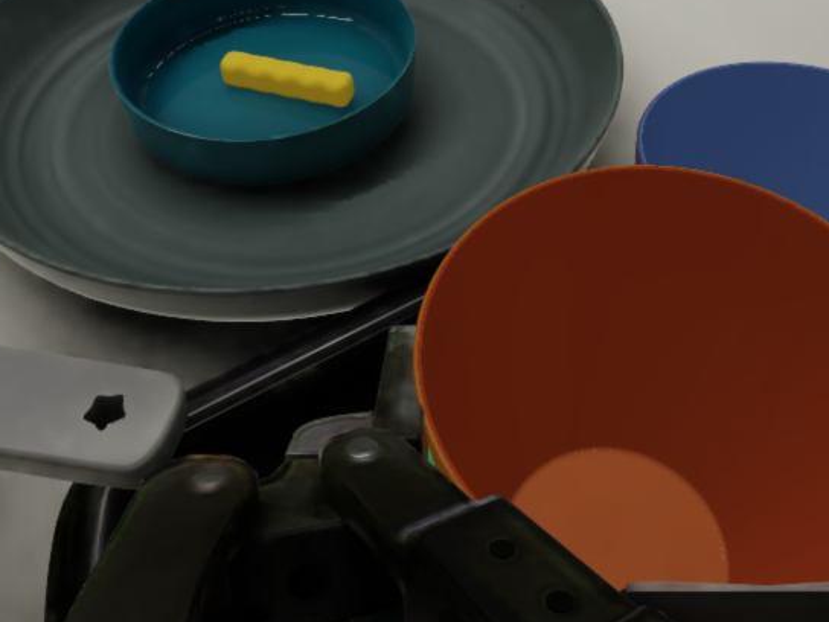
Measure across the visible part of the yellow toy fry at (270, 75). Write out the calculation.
Real size ≈ 5.3 cm
Opposite edges: (221, 66), (353, 91)
Size in the image = sqrt((353 - 221)^2 + (91 - 66)^2) = 134 px
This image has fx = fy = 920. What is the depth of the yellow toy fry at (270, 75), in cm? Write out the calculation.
Depth = focal length * real size / size in the image = 920 * 5.3 / 134 = 36.4 cm
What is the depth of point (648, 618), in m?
0.080
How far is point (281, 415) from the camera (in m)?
0.240
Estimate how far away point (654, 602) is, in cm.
9.4
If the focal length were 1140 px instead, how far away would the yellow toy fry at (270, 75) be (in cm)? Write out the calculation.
Depth = focal length * real size / size in the image = 1140 * 5.3 / 134 = 45.1 cm
